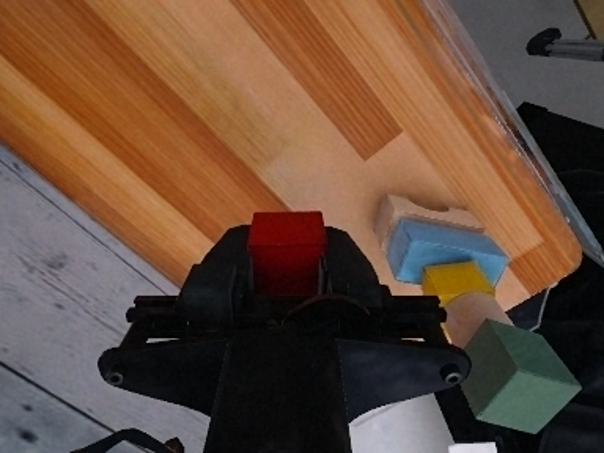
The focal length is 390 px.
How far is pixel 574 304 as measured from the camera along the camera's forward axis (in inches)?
16.18

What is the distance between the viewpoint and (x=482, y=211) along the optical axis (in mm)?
276

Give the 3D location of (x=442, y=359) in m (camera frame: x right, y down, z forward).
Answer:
(0.038, 0.036, 0.105)

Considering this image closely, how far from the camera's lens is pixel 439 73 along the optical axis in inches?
9.26

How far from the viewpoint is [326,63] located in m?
0.232

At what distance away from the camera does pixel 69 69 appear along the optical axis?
0.764 ft

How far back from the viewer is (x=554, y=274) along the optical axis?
300 mm

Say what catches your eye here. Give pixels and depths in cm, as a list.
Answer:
- blue block (417,255): 22.4 cm
- green cube (515,394): 14.9 cm
- yellow cube (442,280): 21.2 cm
- natural wood arch block (389,214): 25.1 cm

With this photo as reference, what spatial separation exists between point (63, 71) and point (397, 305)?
9.28 inches

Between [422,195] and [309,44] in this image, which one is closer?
[309,44]

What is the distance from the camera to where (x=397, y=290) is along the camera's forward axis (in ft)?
1.002

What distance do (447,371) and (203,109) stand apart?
20.5 centimetres

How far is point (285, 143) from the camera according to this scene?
25.4 cm

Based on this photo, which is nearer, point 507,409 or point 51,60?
point 507,409

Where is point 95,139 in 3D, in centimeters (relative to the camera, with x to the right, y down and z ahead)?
(-13.4, -5.6, 25.1)

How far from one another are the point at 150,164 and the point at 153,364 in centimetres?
18.3

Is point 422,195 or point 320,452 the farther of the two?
point 422,195

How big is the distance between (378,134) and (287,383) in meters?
0.195
